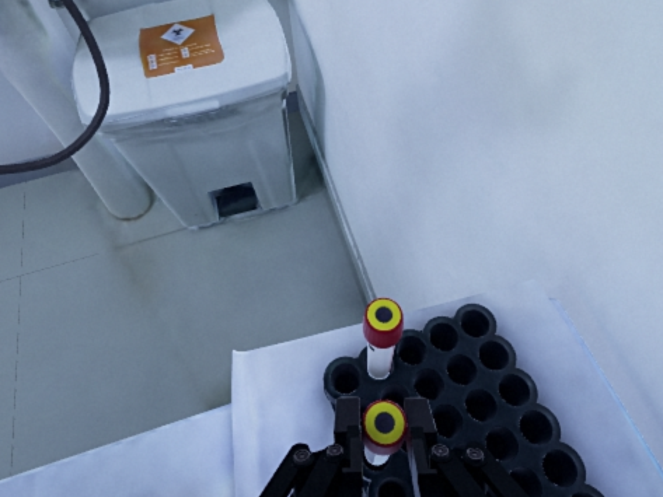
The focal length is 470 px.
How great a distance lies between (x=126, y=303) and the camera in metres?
1.15

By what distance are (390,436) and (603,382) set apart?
15.5 centimetres

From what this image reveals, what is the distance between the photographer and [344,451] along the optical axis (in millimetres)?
145

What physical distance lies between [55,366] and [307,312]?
1.901 ft

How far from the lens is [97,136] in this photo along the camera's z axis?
1.04 m

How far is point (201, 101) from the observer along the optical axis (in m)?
0.80

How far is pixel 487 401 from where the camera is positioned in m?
0.24

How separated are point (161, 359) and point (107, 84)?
1.02m

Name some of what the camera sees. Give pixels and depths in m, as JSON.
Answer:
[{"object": "red-capped tube", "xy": [386, 314], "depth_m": 0.187}, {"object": "white bin", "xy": [226, 154], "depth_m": 0.981}]

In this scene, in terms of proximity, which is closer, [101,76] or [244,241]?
[101,76]

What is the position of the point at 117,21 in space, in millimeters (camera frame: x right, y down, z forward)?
(-426, -451, 916)

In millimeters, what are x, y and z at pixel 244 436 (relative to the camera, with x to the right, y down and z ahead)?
(-43, 93, 240)

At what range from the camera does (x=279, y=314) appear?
111.7cm

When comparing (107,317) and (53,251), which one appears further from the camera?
(53,251)

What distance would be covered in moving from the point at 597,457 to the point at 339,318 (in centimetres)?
87.9

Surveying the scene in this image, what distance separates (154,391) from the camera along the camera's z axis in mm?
1049

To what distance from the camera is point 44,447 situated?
100.8 cm

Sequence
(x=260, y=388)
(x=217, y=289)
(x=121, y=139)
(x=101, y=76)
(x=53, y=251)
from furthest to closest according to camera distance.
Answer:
(x=53, y=251) > (x=217, y=289) > (x=121, y=139) > (x=260, y=388) > (x=101, y=76)
